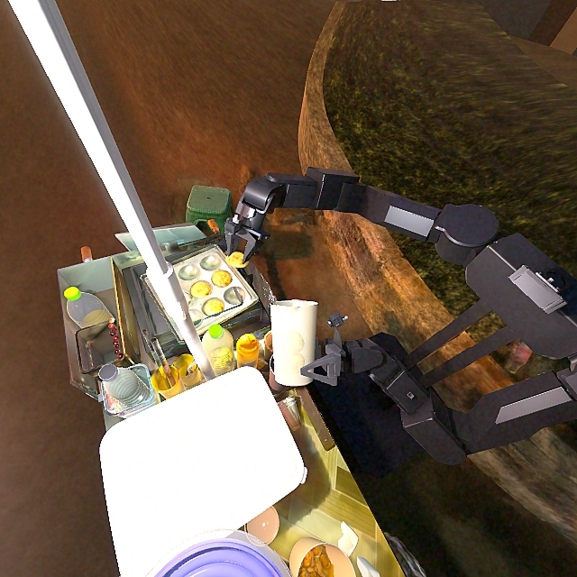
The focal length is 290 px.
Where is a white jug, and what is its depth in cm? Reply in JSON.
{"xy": [293, 322], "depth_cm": 59.6}
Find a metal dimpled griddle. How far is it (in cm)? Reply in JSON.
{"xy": [203, 261], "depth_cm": 90.6}
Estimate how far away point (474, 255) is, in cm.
69.0
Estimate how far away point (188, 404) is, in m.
0.673
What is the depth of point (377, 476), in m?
1.334
